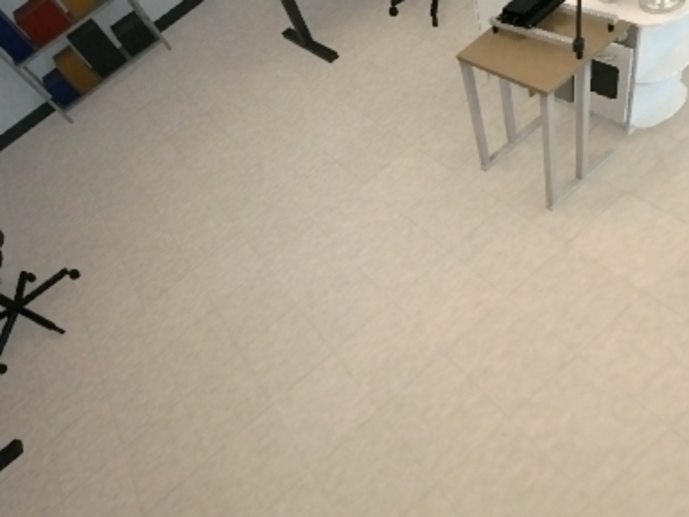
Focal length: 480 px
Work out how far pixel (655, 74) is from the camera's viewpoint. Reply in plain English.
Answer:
Along the camera's viewing axis, pixel (655, 74) is 1.72m out.
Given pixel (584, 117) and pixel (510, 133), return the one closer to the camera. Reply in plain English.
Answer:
Out of pixel (584, 117) and pixel (510, 133), closest to the camera is pixel (584, 117).
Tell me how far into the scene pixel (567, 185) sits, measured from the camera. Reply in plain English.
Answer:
From the look of it, pixel (567, 185) is 1.88m from the camera.
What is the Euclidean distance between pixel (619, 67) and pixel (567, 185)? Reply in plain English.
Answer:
In the real scene, pixel (619, 67) and pixel (567, 185) are separated by 0.45m, point to point.
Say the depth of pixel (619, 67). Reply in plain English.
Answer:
Relative to the camera, pixel (619, 67) sits at a depth of 1.73m.
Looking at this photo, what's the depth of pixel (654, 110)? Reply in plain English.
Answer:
Seen from the camera, pixel (654, 110) lies at a depth of 1.90m.
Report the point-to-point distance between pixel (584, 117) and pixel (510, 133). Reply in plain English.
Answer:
The real-world distance between pixel (584, 117) and pixel (510, 133) is approximately 0.45m.
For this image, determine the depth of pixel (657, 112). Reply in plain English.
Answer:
The camera sees pixel (657, 112) at a depth of 1.88m.
